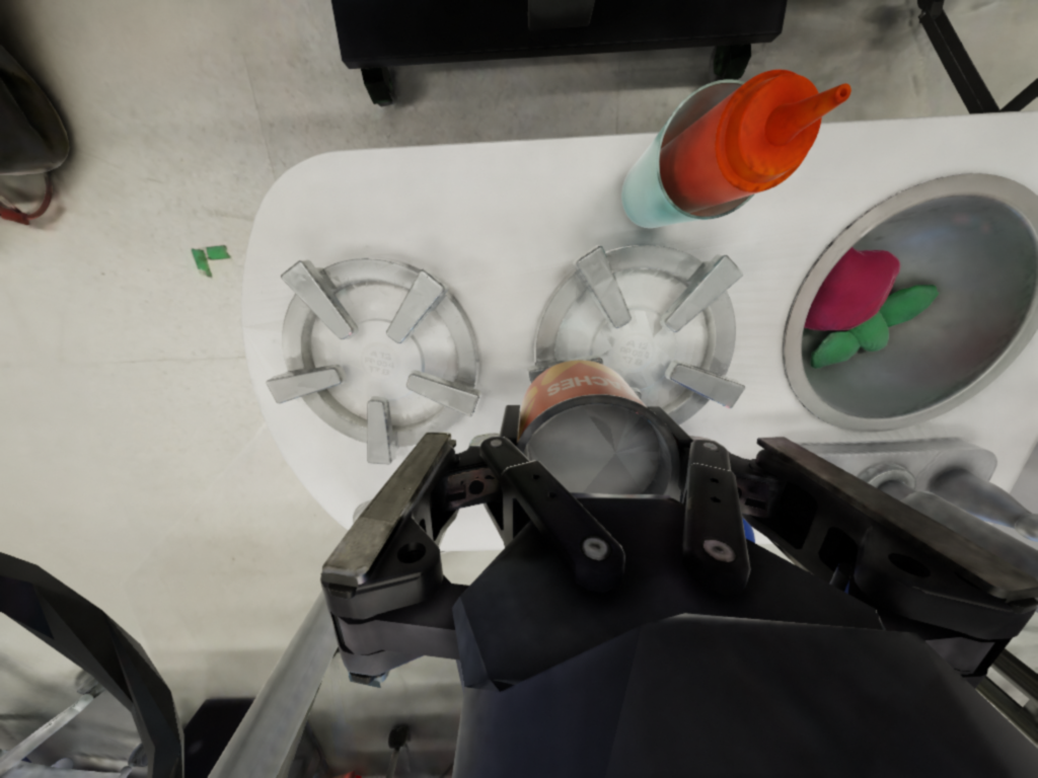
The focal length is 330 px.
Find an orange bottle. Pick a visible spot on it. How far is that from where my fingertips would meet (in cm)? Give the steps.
Where the fingertips would meet: at (580, 419), depth ≈ 16.9 cm
Orange bottle: at (741, 158), depth ≈ 10.9 cm
Ahead = object depth - fingertip depth = 10.9 - 16.9 = -6.0 cm
Right of the fingertips ≈ 4.3 cm
Down from the fingertips ≈ -9.2 cm
Straight-line distance = √(ahead² + right² + down²) = √((-6.0)² + 4.3² + (-9.2)²) = 11.8 cm
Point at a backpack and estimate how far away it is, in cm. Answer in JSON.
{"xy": [43, 143], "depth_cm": 52.9}
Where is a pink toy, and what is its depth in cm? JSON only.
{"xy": [854, 288], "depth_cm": 22.0}
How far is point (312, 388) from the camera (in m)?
0.213
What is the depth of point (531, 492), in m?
0.085
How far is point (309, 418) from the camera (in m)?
0.248
